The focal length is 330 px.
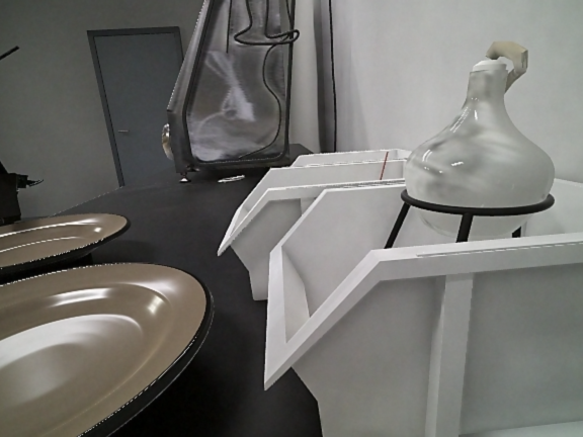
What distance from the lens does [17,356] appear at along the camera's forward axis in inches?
9.30

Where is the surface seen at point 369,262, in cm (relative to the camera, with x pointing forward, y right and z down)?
(14.0, 3.3, 1.9)

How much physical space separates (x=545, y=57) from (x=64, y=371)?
1.405 ft

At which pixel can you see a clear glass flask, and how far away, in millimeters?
[496,171], 168 millimeters

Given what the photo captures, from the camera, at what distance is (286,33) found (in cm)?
101.9

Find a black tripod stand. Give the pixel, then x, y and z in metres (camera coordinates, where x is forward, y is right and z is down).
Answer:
[494, 211], at (0.171, 0.106, -0.003)

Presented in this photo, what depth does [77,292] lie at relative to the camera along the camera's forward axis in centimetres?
29.3

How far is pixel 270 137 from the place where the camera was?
3.662 ft

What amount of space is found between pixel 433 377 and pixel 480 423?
49 millimetres

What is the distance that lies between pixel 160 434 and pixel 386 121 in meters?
0.629

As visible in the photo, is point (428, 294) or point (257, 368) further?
point (257, 368)

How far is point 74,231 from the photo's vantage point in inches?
19.93

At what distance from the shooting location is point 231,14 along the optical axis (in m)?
1.015

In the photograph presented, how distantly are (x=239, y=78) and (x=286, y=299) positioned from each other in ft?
3.305

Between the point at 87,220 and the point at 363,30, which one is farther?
the point at 363,30

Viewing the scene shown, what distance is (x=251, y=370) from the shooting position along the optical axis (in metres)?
0.244

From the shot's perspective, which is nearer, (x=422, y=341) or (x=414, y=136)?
(x=422, y=341)

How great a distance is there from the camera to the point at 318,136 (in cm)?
171.3

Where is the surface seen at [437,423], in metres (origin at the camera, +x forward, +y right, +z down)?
(0.161, 0.072, 0.100)
